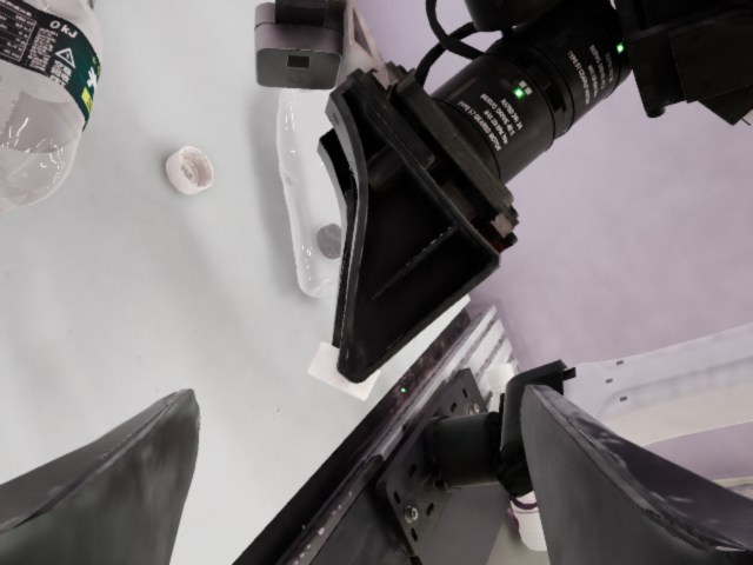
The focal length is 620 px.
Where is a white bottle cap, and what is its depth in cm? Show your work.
Pixel: (187, 174)
Edge pixels: (179, 150), (199, 191)
Span in the image = √((199 − 179)² + (191 − 150)²) = 46 px
Physical span ≈ 3.0 cm
Depth = focal length × physical span ÷ span in the image = 620 × 3.0 ÷ 46 = 40.4 cm
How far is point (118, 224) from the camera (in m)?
0.37
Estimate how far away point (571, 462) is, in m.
0.11
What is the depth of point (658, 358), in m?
0.45
